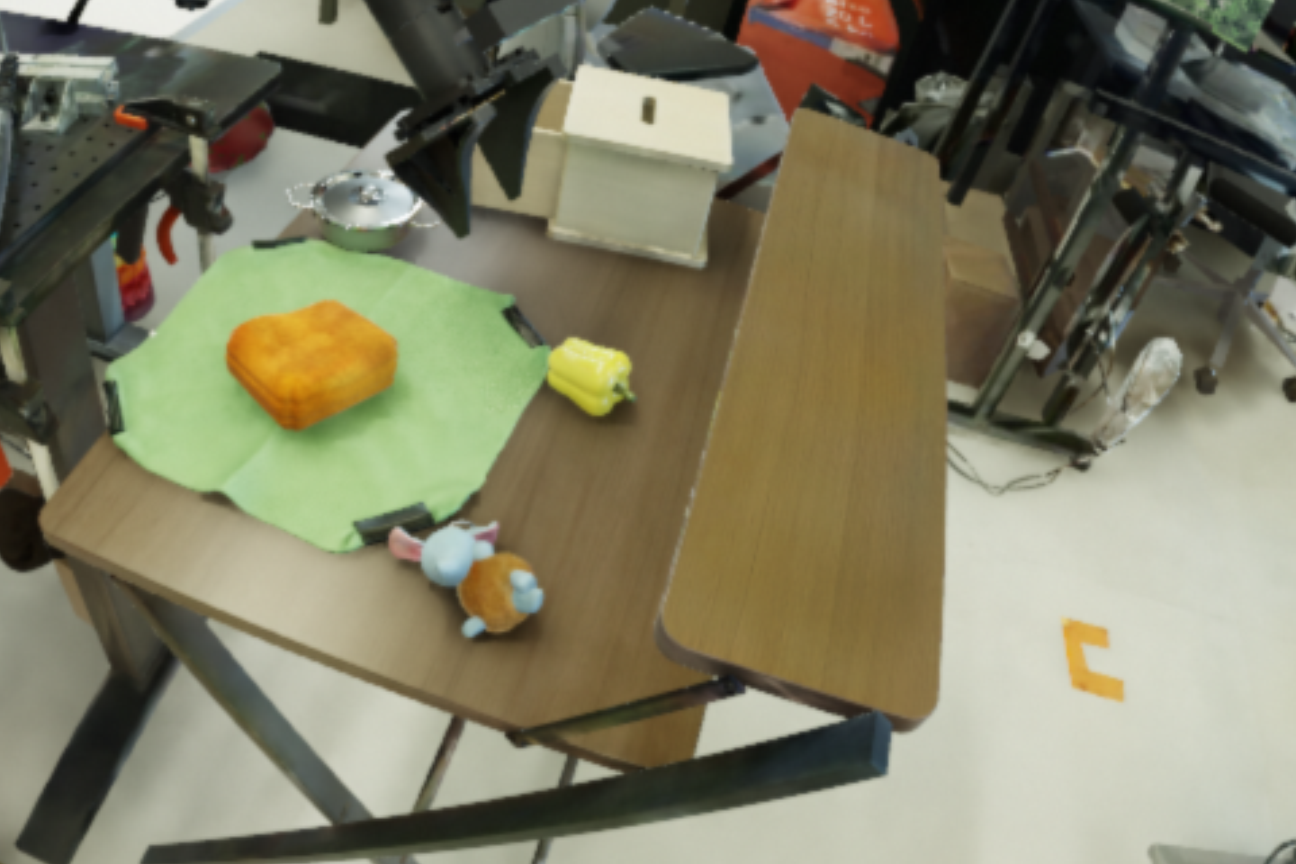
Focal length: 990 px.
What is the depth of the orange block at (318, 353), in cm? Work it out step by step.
True size ≈ 10.6 cm
Edge pixels: (245, 390), (377, 324)
Size in pixels = √((377 − 245)² + (390 − 324)²) = 148 px
Depth = focal length × true size ÷ size in pixels = 990 × 10.6 ÷ 148 = 70.9 cm
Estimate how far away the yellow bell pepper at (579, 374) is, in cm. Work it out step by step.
True size ≈ 6.2 cm
Edge pixels: (548, 365), (628, 390)
Size in pixels = √((628 − 548)² + (390 − 365)²) = 84 px
Depth = focal length × true size ÷ size in pixels = 990 × 6.2 ÷ 84 = 73.1 cm
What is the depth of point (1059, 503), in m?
1.807
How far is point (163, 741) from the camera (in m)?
1.170
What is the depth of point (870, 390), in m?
0.626
